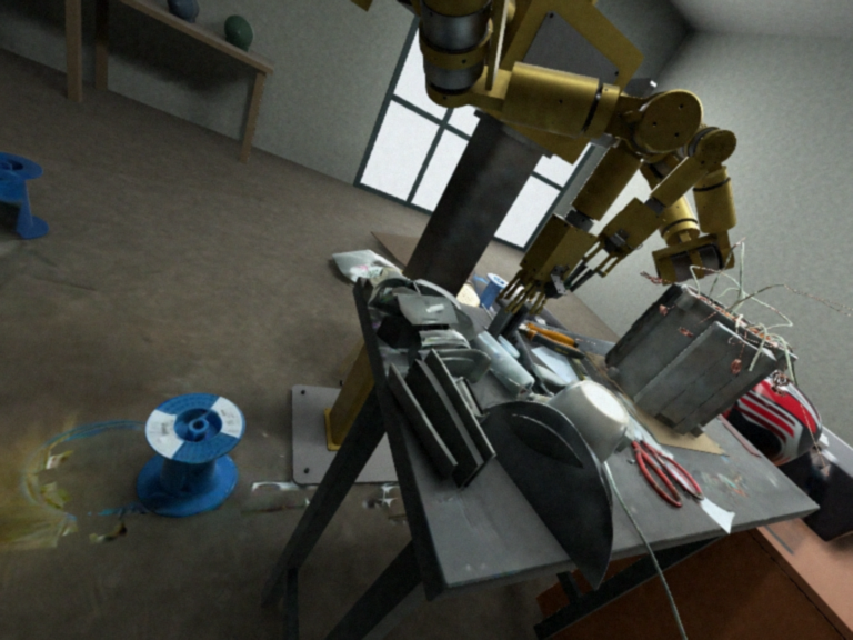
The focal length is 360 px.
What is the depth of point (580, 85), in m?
0.430
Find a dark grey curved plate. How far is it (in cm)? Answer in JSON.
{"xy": [542, 437], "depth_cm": 40.1}
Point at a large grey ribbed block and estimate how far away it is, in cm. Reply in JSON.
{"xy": [683, 343], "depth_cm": 67.8}
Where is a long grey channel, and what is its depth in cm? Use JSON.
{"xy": [453, 437], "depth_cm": 38.1}
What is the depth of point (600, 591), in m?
1.053
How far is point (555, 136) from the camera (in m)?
0.853
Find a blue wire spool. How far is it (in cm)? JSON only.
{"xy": [164, 485], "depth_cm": 101.9}
